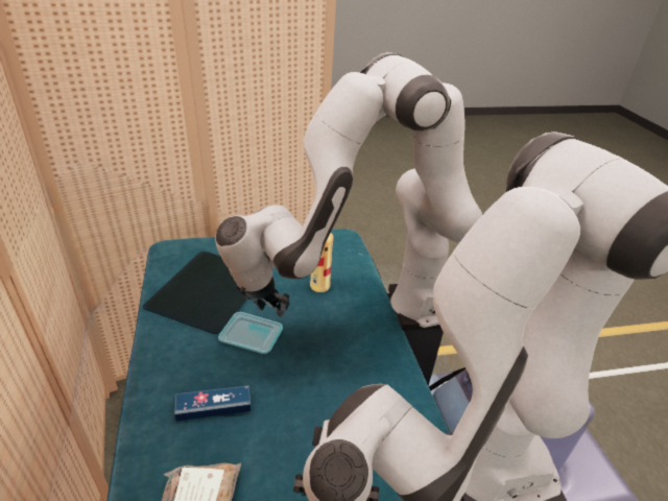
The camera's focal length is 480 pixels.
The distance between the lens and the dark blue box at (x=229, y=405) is 1.1 metres.
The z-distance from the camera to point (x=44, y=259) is 1.3 metres.
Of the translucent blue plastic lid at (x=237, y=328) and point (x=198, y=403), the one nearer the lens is point (x=198, y=403).
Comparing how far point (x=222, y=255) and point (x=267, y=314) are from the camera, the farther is point (x=267, y=314).
